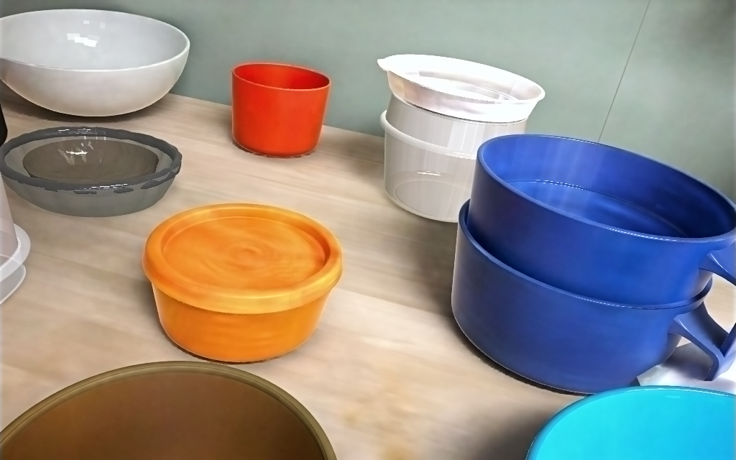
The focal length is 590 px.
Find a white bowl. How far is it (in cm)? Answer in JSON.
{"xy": [104, 62], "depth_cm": 49.7}
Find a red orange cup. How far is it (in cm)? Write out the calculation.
Pixel: (276, 121)
Edges: (232, 104), (324, 115)
Apparent size = √((324 − 232)² + (115 − 104)²) = 93 px
Actual size ≈ 6.6 cm
Depth = focal length × actual size ÷ apparent size = 590 × 6.6 ÷ 93 = 41.9 cm
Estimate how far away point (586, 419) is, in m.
0.183
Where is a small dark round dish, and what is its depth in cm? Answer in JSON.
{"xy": [44, 169], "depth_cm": 33.5}
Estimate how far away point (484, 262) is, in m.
0.236
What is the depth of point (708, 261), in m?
0.212
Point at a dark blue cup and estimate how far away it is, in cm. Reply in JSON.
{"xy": [520, 328], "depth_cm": 23.3}
